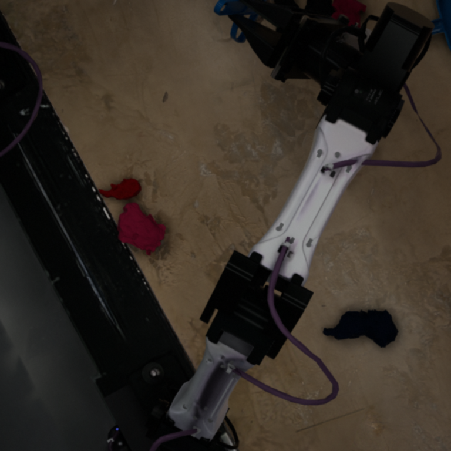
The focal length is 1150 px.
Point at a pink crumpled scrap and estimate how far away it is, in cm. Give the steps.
Pixel: (129, 226)
Opposite edges: (119, 217), (161, 240)
Apparent span = √((161 - 119)² + (240 - 217)²) = 48 px
True span ≈ 6.5 cm
Distance = focal length × true span / apparent span = 1150 × 6.5 / 48 = 155.7 cm
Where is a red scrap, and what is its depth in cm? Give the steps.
Pixel: (123, 188)
Opposite edges: (106, 197), (139, 183)
Apparent span = √((139 - 106)² + (197 - 183)²) = 36 px
True span ≈ 4.8 cm
Distance = focal length × true span / apparent span = 1150 × 4.8 / 36 = 153.3 cm
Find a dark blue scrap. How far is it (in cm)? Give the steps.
Pixel: (352, 326)
Opposite edges: (339, 321), (398, 331)
Apparent span = √((398 - 339)² + (331 - 321)²) = 60 px
True span ≈ 7.8 cm
Distance = focal length × true span / apparent span = 1150 × 7.8 / 60 = 149.5 cm
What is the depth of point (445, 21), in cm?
153.4
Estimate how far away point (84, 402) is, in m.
1.540
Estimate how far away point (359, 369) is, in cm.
153.1
